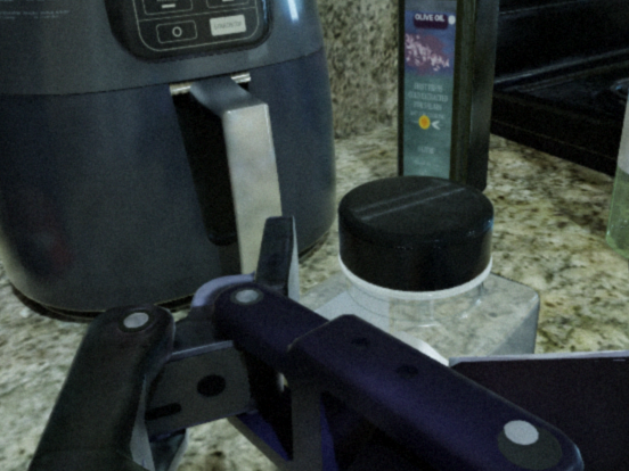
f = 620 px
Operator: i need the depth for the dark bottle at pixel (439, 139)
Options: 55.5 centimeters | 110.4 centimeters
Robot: 55.5 centimeters
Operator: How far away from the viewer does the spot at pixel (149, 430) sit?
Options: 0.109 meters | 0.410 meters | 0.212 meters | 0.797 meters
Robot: 0.109 meters
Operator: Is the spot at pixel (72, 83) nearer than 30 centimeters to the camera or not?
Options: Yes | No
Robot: No
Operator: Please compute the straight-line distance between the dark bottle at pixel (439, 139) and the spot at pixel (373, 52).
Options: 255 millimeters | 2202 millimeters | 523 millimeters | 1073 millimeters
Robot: 255 millimeters
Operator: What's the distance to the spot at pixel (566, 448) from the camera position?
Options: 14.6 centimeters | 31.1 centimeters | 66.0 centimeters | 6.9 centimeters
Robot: 6.9 centimeters
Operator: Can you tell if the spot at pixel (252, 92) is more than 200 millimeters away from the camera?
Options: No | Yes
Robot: Yes
